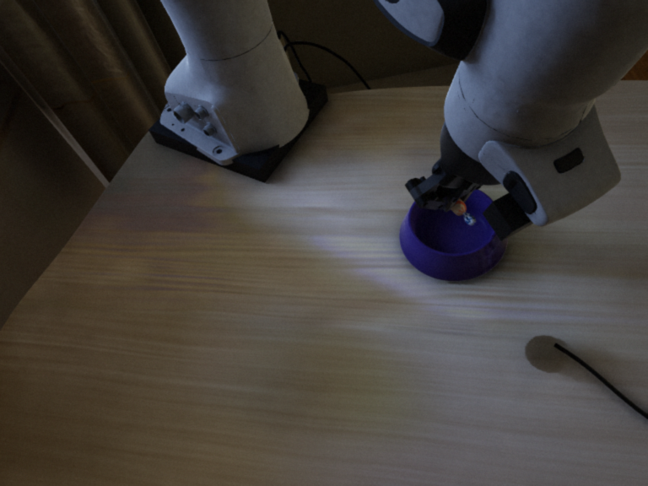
Of the spot at (570, 224) and the spot at (489, 418), which lies nearer to the camera?
(A) the spot at (489, 418) (B) the spot at (570, 224)
=> A
Camera-to-spot at (124, 436) range?
(A) 53.4 centimetres (B) 26.5 centimetres
=> A
What's the distance to the spot at (604, 475) from the camera position?
(A) 94.7 centimetres (B) 44.2 centimetres
=> B
How far does the spot at (209, 335) lie from the point of view of this shot?
(A) 26.8 centimetres (B) 58.2 centimetres
=> B
What is the depth value of the spot at (218, 318)?
(A) 258.5 centimetres (B) 96.8 centimetres (C) 59.2 centimetres (D) 158.2 centimetres
=> C
How far off is the spot at (201, 389) from whoever took this picture?
(A) 16.0 centimetres (B) 8.7 centimetres (C) 29.6 centimetres (D) 54.8 centimetres
=> D
